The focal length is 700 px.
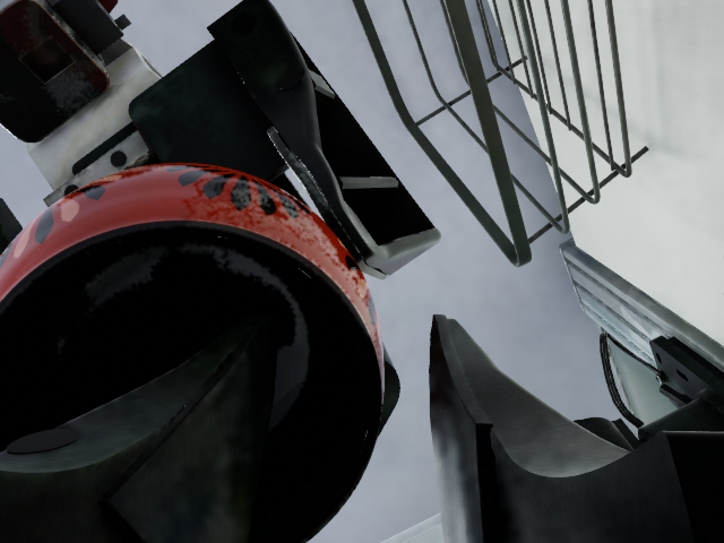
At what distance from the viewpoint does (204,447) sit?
0.099 m

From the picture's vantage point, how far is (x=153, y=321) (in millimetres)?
174

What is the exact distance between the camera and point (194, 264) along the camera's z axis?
0.563 feet

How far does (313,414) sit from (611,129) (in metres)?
0.407

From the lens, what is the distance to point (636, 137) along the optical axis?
0.473 m

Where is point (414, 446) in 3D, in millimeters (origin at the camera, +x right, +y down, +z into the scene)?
(63, 210, 832)

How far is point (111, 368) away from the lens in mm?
172

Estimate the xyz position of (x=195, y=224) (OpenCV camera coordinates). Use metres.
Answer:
(-0.028, -0.008, 0.117)

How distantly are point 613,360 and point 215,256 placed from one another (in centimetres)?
72.0

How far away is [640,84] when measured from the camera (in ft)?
1.417

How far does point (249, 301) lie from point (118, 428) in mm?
93

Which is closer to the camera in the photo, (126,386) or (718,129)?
(126,386)

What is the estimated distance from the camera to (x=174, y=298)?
0.571 feet

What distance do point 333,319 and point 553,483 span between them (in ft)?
0.403

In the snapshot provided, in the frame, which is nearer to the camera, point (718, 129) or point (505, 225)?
point (718, 129)

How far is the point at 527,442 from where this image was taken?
0.078 meters

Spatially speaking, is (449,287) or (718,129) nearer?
(718,129)
